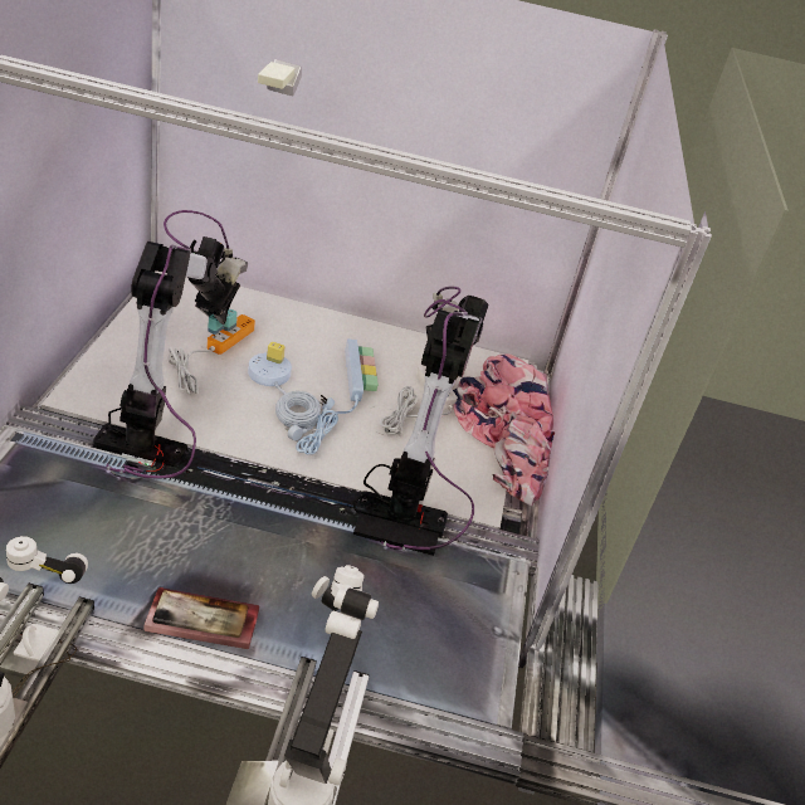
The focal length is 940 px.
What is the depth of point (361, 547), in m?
2.003
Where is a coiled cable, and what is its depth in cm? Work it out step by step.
Position in the image: (308, 420)
Opposite edges: (281, 422), (319, 401)
Apparent size = sqrt((319 - 281)^2 + (422 - 401)^2) = 43 px
Physical size: about 10.7 cm
Distance = focal length * physical size / apparent size = 940 * 10.7 / 43 = 233.9 cm
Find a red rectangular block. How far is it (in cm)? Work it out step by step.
Position in the image: (174, 630)
Opposite edges: (149, 608), (255, 627)
Apparent size = sqrt((255 - 149)^2 + (627 - 608)^2) = 108 px
Physical size: about 20.0 cm
Distance = focal length * physical size / apparent size = 940 * 20.0 / 108 = 174.1 cm
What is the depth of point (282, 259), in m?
2.704
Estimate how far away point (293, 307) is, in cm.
269.5
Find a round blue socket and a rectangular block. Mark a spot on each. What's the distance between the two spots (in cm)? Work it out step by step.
Round blue socket: pixel (257, 372), depth: about 237.8 cm
Rectangular block: pixel (219, 623), depth: about 174.5 cm
Difference across the image: about 48.7 cm
Depth difference = 237.8 - 174.5 = 63.3 cm
Total distance = sqrt(difference across the image^2 + depth difference^2) = sqrt(48.7^2 + 63.3^2) = 79.9 cm
